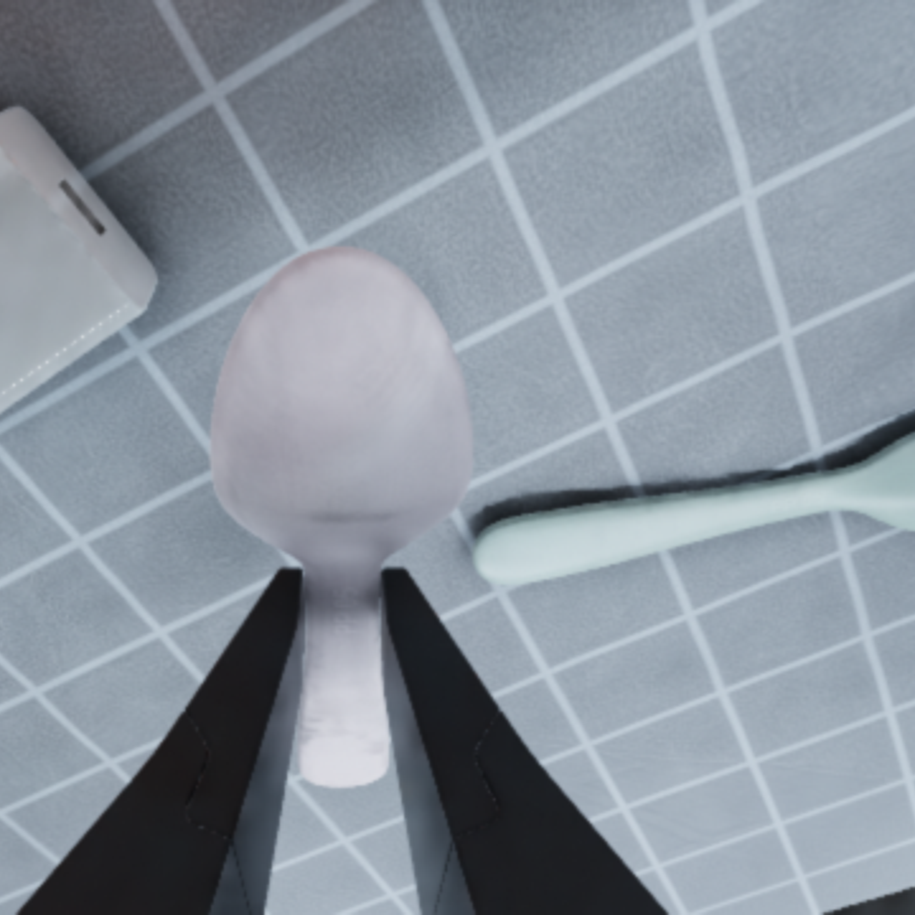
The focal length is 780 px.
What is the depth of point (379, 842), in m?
0.290
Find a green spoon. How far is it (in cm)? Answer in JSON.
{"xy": [593, 537], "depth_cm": 21.8}
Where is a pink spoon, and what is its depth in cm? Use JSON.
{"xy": [377, 423], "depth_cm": 8.8}
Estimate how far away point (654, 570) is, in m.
0.234
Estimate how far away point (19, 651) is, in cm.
23.8
